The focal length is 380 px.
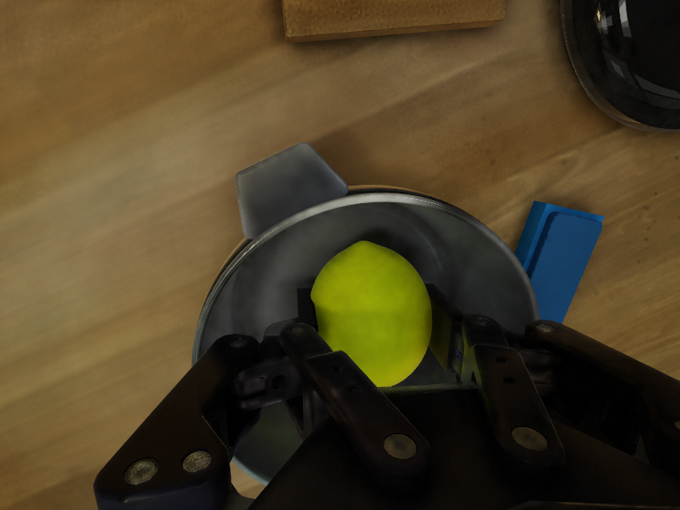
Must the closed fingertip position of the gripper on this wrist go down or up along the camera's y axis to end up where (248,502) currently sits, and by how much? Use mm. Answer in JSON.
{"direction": "down", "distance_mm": 26}

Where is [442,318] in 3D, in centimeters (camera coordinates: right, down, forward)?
(3.8, 2.4, 14.5)

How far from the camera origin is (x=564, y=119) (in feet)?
0.60

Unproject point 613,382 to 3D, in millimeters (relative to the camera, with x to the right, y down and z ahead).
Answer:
(72, 34, 104)

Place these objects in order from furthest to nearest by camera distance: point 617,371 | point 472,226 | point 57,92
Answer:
point 57,92, point 472,226, point 617,371

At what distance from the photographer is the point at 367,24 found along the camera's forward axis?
0.488 ft

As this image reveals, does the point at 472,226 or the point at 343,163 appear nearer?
the point at 472,226

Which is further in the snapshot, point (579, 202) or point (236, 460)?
point (579, 202)

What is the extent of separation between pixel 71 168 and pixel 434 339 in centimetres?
16.8

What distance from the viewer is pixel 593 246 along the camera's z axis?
0.19 meters

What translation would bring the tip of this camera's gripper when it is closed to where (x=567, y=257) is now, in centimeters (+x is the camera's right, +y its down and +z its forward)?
(9.9, -2.1, 1.4)

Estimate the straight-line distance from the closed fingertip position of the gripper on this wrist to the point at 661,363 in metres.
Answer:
0.19

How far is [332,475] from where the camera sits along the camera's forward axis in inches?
2.86

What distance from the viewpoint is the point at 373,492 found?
0.226 feet

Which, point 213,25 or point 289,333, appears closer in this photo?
point 289,333

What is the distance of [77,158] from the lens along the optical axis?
15.3cm

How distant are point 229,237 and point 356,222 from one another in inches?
2.35

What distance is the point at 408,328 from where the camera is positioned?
0.14m

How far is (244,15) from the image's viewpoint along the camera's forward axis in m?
0.15

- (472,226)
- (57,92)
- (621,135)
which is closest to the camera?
(472,226)

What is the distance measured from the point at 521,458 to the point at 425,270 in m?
0.12

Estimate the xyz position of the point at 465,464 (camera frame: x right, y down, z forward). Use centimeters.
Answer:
(2.4, 4.1, 7.6)

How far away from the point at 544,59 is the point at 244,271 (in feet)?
0.54

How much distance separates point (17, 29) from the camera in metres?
0.14

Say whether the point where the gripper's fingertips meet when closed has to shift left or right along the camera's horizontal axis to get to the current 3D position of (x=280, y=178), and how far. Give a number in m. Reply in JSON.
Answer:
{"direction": "left", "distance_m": 0.029}

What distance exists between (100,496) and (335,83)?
0.516 feet

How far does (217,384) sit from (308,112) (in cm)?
11.9
